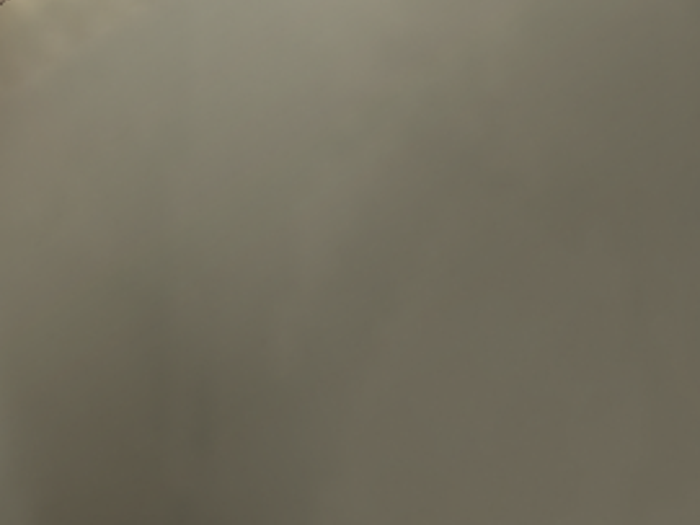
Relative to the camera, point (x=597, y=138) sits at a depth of 6.5 inches.
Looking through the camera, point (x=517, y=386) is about 6.4 inches away.
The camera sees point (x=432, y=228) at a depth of 6.5 inches.
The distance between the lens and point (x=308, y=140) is 6.6 inches.
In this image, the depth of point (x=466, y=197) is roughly 6.5 inches.
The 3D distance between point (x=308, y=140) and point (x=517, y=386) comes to 1.2 inches.
